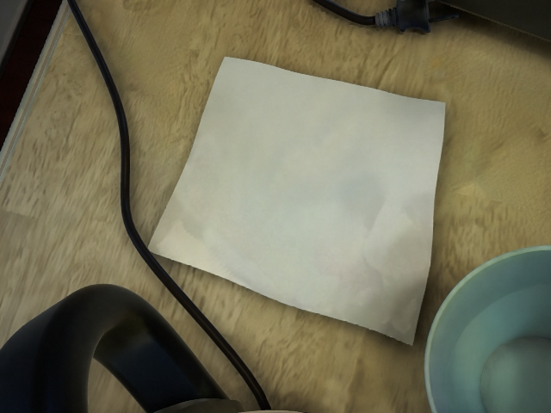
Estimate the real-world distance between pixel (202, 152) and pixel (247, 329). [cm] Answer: 11.6 centimetres.
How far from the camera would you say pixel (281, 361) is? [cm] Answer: 39.2 centimetres.
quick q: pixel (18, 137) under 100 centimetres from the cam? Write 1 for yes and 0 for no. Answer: 1
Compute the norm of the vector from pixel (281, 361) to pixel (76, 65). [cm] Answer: 26.2 centimetres.
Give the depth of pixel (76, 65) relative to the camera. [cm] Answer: 49.9 centimetres.
